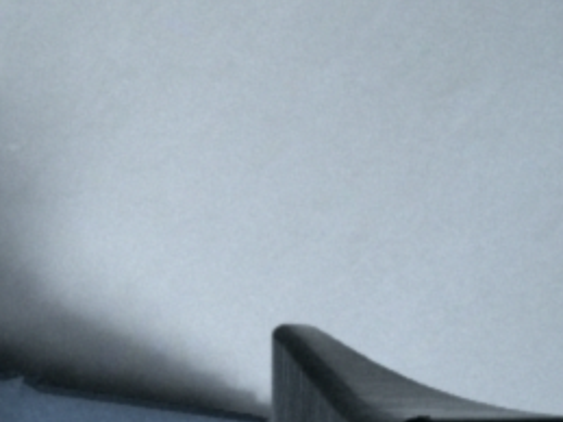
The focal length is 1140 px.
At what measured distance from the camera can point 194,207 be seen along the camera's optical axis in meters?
0.302

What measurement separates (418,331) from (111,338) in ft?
0.315

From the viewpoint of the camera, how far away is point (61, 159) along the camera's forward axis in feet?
0.921

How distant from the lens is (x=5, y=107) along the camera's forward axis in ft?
0.878

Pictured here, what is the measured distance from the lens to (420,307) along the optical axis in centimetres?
35.0

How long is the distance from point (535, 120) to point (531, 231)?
0.127 ft

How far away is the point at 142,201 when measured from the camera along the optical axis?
296mm

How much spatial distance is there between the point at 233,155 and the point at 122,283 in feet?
0.157

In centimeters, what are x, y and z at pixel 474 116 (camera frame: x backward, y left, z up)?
(-31.5, -5.1, 2.5)

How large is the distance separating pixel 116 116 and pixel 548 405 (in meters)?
0.194

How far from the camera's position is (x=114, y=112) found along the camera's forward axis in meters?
0.278

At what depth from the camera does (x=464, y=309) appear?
0.356m

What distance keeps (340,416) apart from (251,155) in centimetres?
18.6

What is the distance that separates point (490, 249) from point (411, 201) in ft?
0.113

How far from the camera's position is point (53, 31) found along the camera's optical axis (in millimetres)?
261

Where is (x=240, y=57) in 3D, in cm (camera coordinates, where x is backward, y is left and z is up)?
(-28.1, 1.0, 3.8)

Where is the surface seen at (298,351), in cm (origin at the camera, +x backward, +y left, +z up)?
(-14.2, -0.2, -1.7)

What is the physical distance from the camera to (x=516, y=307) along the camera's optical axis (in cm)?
36.3
